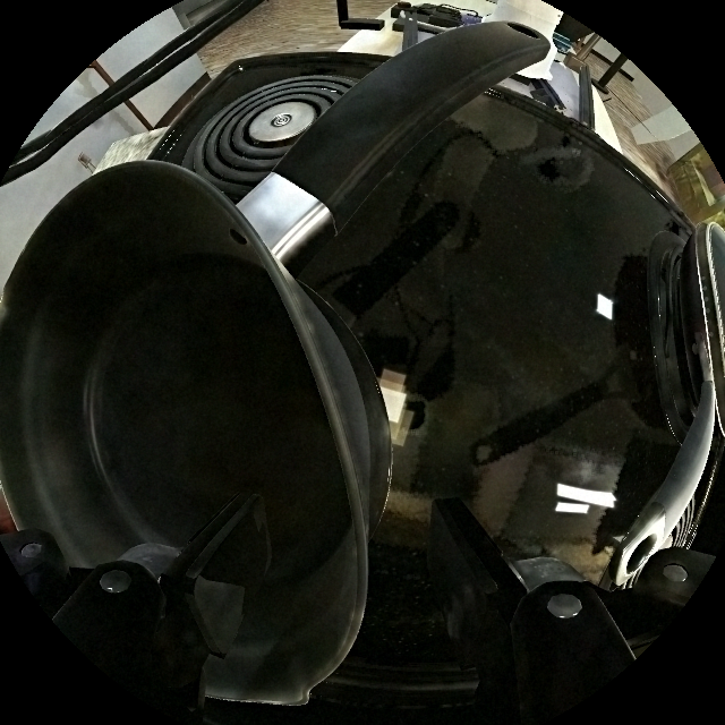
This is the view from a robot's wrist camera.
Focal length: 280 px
To aim the arm at the stove burner coil located at (270, 100), jog it 7.4 cm left and 26.8 cm up.
To aim the arm at point (630, 206), jog it 26.5 cm right and 19.9 cm up.
To aim the arm at point (178, 313), jog it 10.1 cm left and 7.5 cm up.
To aim the arm at point (271, 455), jog it 4.1 cm left and 0.0 cm up.
